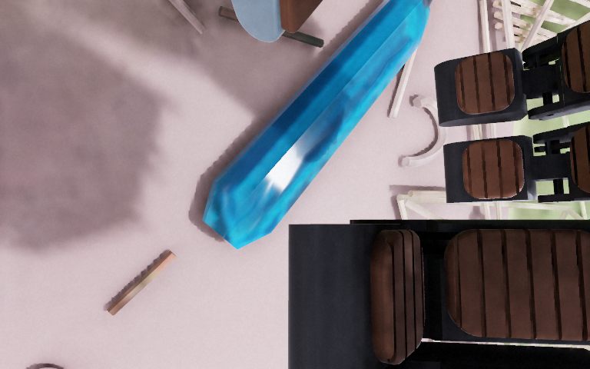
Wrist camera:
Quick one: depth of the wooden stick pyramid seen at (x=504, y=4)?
Approximately 0.210 metres
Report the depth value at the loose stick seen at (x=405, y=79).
Approximately 0.189 metres
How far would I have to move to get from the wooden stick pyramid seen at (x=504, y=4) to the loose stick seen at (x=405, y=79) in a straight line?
Approximately 0.080 metres
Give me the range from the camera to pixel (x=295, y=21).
Approximately 0.085 metres
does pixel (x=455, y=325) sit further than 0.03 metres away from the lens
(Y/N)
Y
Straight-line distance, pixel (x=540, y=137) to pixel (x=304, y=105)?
Approximately 0.082 metres
